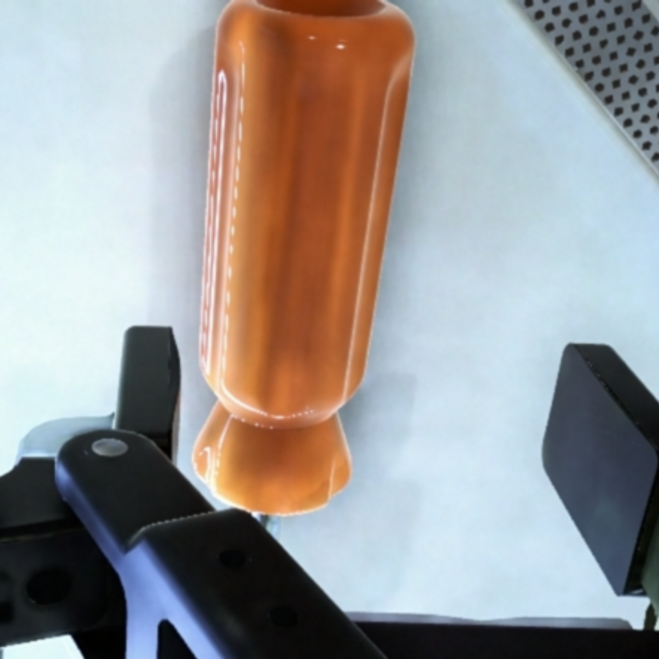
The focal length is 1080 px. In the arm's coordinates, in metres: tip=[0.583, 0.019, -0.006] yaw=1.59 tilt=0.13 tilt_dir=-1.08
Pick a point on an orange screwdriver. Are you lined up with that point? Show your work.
Orange screwdriver: pixel (269, 179)
Where the gripper would land: (356, 335)
Offset right in the picture ≈ -0.016 m
Offset up in the picture ≈ 0.029 m
Picture right, in the arm's axes = (cos(yaw), sin(yaw)) = (cos(1.59), sin(1.59)) = (-0.019, 1.000)
Picture up, in the arm's axes = (-sin(yaw), cos(yaw)) = (-1.000, -0.019)
Move = offset right × picture right + offset up × picture up = -0.016 × (-0.019, 1.000) + 0.029 × (-1.000, -0.019) = (-0.029, -0.017) m
New position = tip + move = (0.583, 0.019) + (-0.029, -0.017) = (0.554, 0.002) m
Distance to move = √((-0.029)² + (-0.017)²) = 0.034 m
Lined up (within 0.02 m)? 0.034 ≥ 0.02, so no
